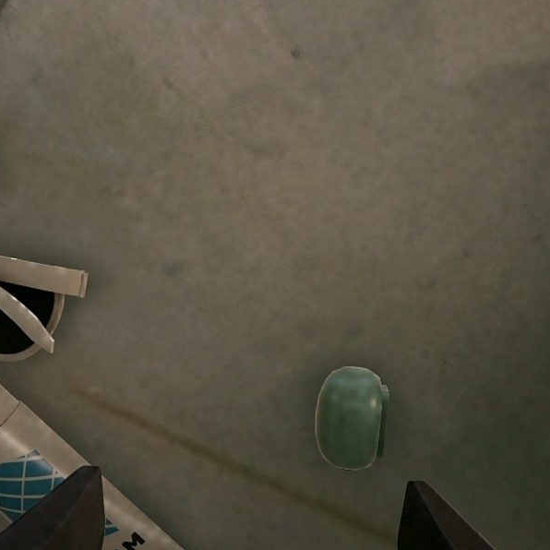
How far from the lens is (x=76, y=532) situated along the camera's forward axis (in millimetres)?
92

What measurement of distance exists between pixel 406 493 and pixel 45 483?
16.1 cm

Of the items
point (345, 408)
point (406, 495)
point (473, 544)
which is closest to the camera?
point (473, 544)

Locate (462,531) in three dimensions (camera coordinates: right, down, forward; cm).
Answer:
(2.5, 3.4, 8.7)

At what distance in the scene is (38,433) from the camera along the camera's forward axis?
23.0 cm

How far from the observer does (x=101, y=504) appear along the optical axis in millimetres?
106

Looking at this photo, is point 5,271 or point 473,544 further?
point 5,271

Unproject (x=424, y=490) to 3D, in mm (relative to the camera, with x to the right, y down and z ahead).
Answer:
(22, 32, 100)

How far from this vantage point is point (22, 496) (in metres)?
0.225

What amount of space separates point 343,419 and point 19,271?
12.1 cm

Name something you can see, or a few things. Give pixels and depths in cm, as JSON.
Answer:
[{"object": "white sunglasses", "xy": [8, 297], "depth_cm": 22.0}]

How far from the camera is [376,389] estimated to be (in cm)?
22.7

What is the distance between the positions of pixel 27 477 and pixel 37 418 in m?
0.021

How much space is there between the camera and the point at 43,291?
9.32 inches

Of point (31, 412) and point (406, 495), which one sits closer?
point (406, 495)

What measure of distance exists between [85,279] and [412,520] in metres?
0.161

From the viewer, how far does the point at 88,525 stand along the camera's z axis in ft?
0.323

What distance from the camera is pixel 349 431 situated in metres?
0.224
